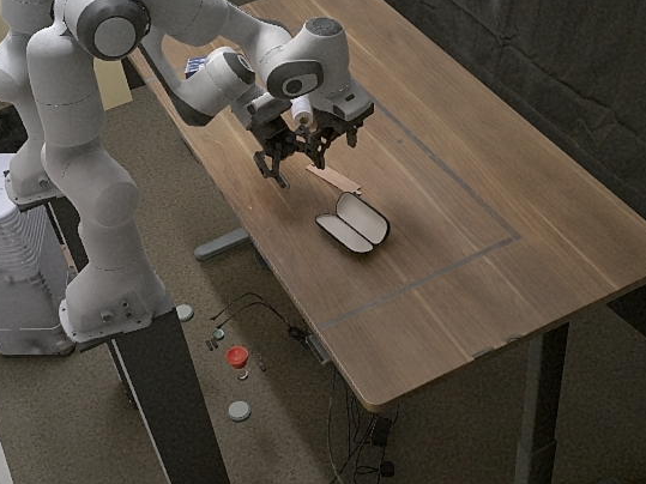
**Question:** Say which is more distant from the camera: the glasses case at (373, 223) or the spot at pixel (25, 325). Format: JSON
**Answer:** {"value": "spot at pixel (25, 325)"}

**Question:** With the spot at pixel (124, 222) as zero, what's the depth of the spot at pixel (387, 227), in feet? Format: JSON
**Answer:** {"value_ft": 0.9}

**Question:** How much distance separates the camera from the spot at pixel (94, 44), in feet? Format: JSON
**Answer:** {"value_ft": 4.8}

